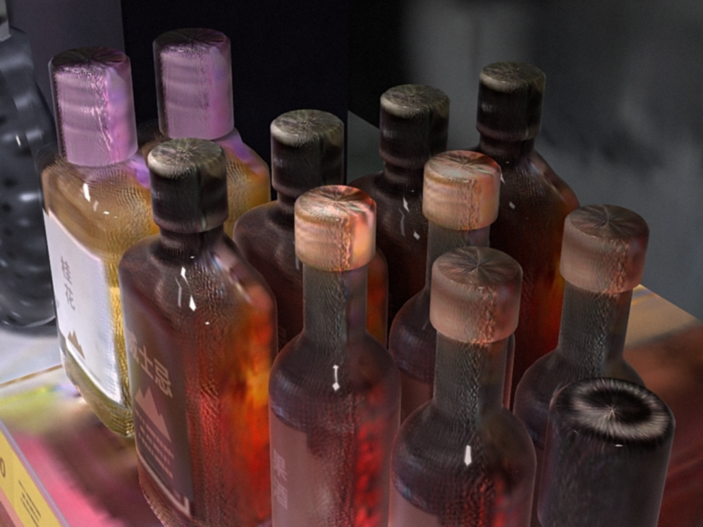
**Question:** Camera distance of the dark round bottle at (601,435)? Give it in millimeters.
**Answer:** 254 millimetres.

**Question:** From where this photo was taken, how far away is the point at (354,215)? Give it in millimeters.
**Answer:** 376 millimetres.

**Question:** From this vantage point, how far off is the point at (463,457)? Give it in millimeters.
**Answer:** 364 millimetres.

